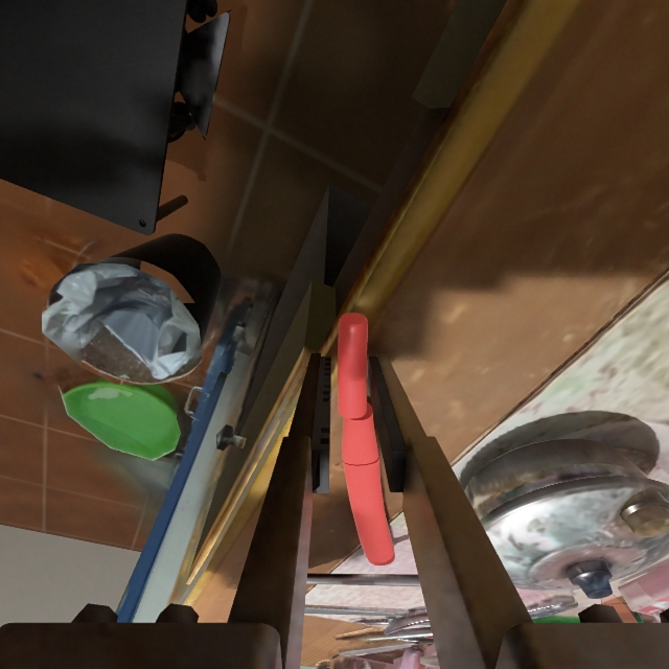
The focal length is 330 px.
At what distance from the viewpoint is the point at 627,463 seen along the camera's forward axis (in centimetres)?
13.4

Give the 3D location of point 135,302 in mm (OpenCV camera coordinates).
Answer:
(-465, -74, 773)

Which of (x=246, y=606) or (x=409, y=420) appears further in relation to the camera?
(x=409, y=420)

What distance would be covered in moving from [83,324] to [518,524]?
86.9 centimetres

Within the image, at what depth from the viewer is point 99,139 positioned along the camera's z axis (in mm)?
489

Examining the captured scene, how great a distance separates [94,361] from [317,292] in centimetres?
76.1

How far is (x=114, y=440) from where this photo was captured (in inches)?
45.79

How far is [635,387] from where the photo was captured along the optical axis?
130mm

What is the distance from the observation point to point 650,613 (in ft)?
0.748

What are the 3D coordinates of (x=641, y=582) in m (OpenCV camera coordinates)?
(0.209, 0.169, 0.225)

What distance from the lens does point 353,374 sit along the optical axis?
0.116 metres

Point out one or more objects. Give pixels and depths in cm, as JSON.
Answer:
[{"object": "lined trash bin", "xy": [130, 338], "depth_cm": 79.5}, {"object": "red stick", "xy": [365, 514], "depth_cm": 16.5}, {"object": "green container", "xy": [129, 421], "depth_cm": 110.1}]

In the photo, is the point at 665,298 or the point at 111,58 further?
the point at 111,58

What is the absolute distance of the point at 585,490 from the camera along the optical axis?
118 millimetres

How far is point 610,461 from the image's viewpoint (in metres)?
0.131

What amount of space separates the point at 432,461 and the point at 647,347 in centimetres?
11.2

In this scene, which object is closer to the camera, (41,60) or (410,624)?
(410,624)

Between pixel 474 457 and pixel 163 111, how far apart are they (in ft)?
1.896
